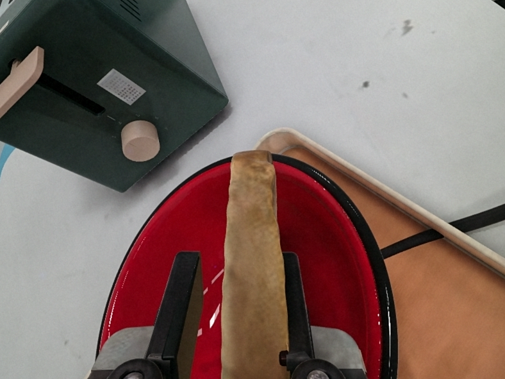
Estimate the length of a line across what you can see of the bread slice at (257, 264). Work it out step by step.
Real size: about 1.5 cm
Endpoints: (225, 264), (283, 264)
Size in the image = 283 - 225 = 58 px
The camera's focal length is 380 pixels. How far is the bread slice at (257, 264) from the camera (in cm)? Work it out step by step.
Depth = focal length * real size / size in the image = 380 * 1.5 / 58 = 9.8 cm
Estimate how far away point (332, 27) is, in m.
0.303
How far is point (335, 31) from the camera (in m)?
0.299
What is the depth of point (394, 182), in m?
0.216
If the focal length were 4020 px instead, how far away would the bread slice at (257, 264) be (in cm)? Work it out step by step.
Depth = focal length * real size / size in the image = 4020 * 1.5 / 58 = 104.0 cm
